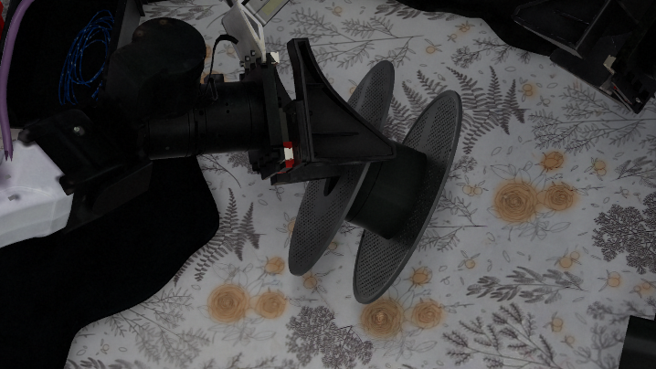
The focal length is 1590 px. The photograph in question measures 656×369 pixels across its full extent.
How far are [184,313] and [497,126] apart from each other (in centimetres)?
35.6

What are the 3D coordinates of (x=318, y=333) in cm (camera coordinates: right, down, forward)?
(-0.9, 14.0, 149.2)

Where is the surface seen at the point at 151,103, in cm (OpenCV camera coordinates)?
(-13.3, -6.1, 120.3)

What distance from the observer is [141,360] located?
150.0cm

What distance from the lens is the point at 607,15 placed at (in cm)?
121.9

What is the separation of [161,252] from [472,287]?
299 mm

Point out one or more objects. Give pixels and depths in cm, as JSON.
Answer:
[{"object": "dark grey round spool", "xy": [397, 188], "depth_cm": 134.0}, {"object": "blue cables", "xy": [67, 88], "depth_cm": 161.4}]

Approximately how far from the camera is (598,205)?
151.6cm

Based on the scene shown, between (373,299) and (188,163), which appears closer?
(373,299)

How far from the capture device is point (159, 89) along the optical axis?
1.19 meters

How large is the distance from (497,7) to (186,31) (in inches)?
18.77

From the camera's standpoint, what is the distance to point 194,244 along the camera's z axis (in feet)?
5.04

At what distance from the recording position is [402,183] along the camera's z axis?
134.1 centimetres

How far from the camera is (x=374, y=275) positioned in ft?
4.50

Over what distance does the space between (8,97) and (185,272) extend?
0.25 meters

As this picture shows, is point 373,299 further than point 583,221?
No

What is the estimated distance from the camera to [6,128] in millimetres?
1161

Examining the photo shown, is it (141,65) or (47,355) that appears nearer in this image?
(141,65)
